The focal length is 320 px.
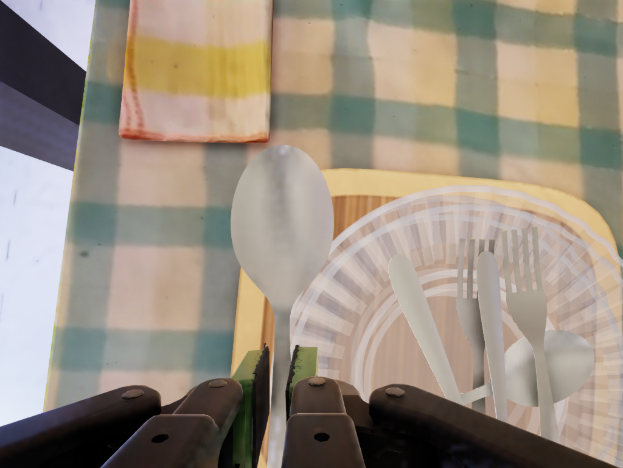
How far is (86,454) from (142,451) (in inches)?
1.55

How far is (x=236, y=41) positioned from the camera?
22.8cm

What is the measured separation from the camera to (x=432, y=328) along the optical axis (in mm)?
164

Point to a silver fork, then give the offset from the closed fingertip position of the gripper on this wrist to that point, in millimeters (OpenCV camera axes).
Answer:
[532, 319], offset (130, -7, 51)

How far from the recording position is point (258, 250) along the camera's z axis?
123 millimetres

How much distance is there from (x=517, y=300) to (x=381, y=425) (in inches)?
5.69

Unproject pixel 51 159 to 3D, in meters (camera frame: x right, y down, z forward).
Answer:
(-0.430, -0.123, 0.532)

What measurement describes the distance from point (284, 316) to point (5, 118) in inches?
19.52

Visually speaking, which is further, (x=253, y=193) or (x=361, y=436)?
(x=253, y=193)

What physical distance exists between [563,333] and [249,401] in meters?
0.182

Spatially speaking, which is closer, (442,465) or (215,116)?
(442,465)

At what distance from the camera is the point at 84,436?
0.204 feet

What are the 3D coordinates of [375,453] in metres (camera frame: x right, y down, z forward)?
(0.013, 0.046, 0.068)

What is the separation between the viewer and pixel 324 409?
0.066 m

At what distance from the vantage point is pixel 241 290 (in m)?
0.227

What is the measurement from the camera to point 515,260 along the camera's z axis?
0.175 metres

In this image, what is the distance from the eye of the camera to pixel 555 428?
17.0 centimetres

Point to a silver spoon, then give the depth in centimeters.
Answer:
(279, 187), 12.5 centimeters

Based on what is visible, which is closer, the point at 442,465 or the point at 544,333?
the point at 442,465
